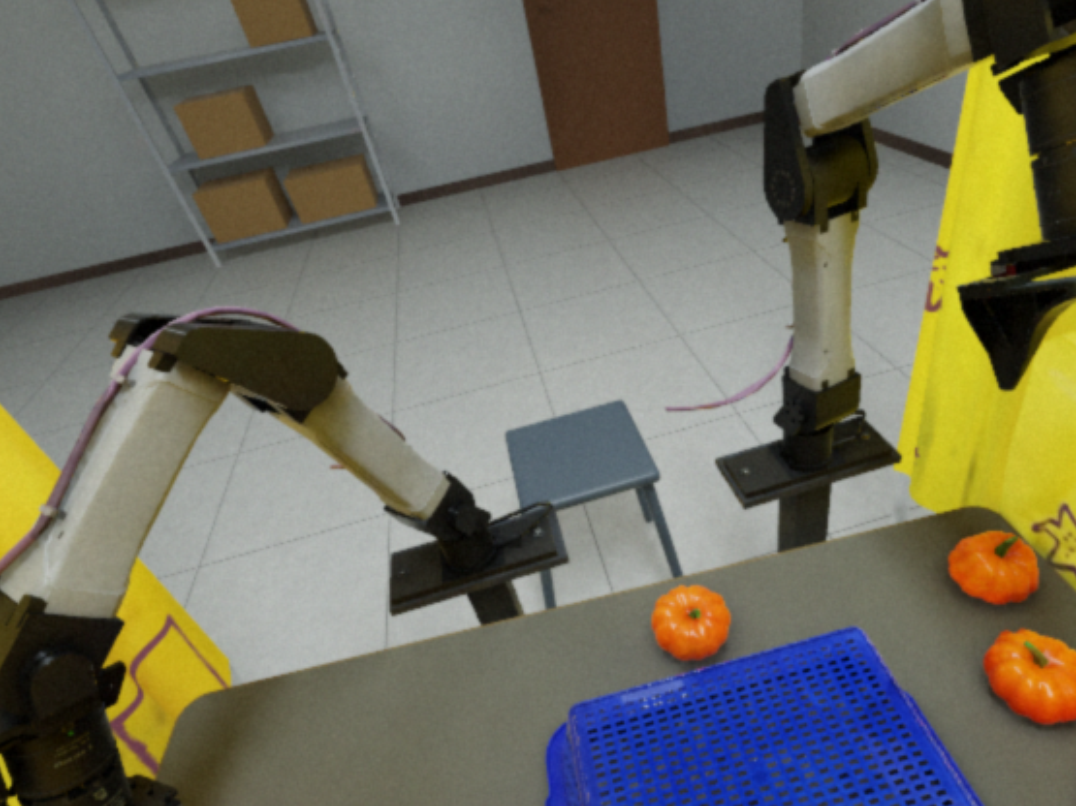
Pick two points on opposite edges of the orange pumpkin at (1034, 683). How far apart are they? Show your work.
Physical size ≈ 7.9 cm
Edge pixels: (1014, 712), (1063, 643)
Size in pixels = √((1063 - 1014)² + (712 - 643)²) = 85 px
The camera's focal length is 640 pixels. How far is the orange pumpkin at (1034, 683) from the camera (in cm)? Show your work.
Depth = focal length × physical size / size in pixels = 640 × 7.9 / 85 = 59.5 cm
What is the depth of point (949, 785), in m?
0.456
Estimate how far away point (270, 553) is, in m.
1.991
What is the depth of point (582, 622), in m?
0.727
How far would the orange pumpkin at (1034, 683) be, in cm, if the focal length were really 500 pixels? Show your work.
Depth = focal length × physical size / size in pixels = 500 × 7.9 / 85 = 46.5 cm
